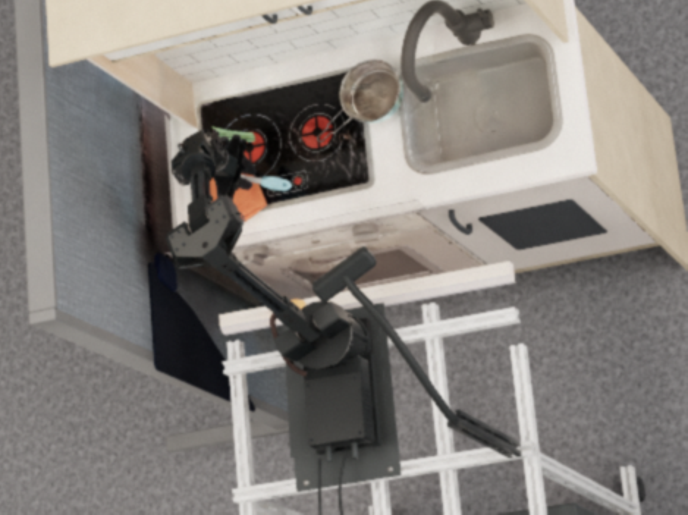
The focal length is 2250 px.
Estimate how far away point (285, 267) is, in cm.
358.0
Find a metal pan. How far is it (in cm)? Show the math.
Position in the image: (377, 97)
Edge pixels: (338, 95), (388, 117)
Span in pixels = √((388 - 338)² + (117 - 95)²) = 55 px
Real span ≈ 8.5 cm
Distance from the camera = focal length · real span / span in pixels = 2250 · 8.5 / 55 = 347.7 cm
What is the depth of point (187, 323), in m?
3.623
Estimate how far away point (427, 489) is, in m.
3.871
